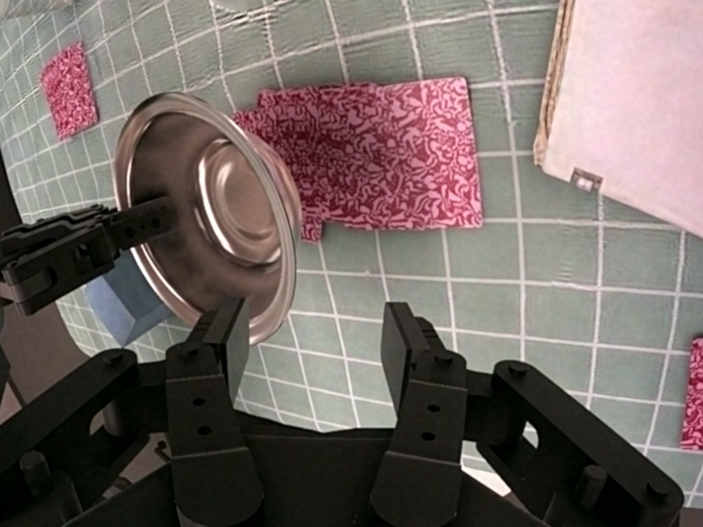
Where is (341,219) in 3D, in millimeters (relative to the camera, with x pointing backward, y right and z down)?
(-309, -7, -29)

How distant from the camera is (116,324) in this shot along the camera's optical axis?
1.359 ft

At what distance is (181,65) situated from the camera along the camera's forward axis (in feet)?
1.08

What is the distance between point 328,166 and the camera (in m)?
0.30

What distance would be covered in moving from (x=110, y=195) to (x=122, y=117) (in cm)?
9.0

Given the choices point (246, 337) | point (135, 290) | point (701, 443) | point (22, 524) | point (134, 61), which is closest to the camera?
point (22, 524)

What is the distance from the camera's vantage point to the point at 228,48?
300 millimetres

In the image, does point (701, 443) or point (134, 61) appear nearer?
point (701, 443)

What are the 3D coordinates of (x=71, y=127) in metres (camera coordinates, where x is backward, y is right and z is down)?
(-0.425, -0.294, -0.149)

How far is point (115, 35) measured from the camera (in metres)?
0.35

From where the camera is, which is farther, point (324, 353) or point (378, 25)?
point (324, 353)

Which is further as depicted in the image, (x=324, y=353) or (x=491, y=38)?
(x=324, y=353)

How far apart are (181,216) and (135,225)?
0.04 meters

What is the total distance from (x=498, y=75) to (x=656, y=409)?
22.5cm

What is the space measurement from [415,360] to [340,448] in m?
0.05

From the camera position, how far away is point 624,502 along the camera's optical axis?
0.07 m

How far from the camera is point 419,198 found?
27.8 centimetres

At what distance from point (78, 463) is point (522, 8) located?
0.26 meters

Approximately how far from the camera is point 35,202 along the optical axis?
0.56 m

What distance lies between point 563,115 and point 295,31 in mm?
179

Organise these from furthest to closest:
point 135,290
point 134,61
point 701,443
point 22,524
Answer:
point 135,290
point 134,61
point 701,443
point 22,524

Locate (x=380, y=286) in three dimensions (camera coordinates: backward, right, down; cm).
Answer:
(-32.5, 2.0, 1.6)

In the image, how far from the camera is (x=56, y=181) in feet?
1.66
